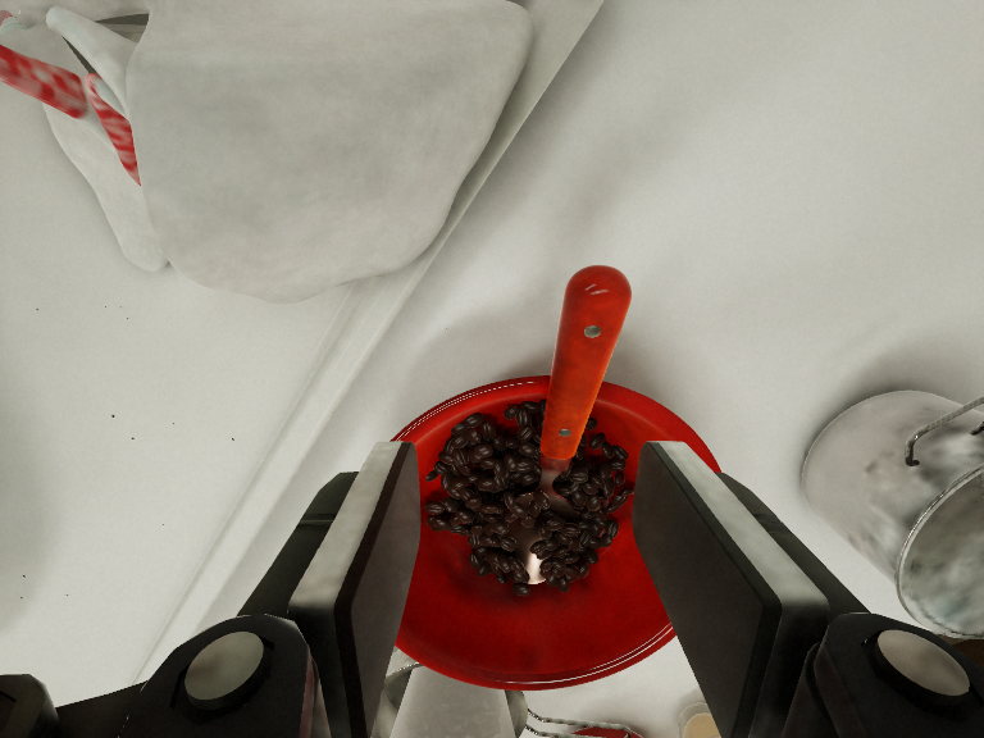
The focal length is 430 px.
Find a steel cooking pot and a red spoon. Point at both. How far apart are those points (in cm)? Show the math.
Steel cooking pot: at (873, 506), depth ≈ 19.5 cm
Red spoon: at (583, 322), depth ≈ 11.8 cm
Difference in the image plane ≈ 16.5 cm
Depth difference = 19.5 − 11.8 = 7.7 cm
Total distance = √(difference in the image plane² + depth difference²) = √(16.5² + 7.7²) = 18.2 cm
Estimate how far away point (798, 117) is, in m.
0.183
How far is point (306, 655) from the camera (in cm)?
3.6
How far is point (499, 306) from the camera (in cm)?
20.5
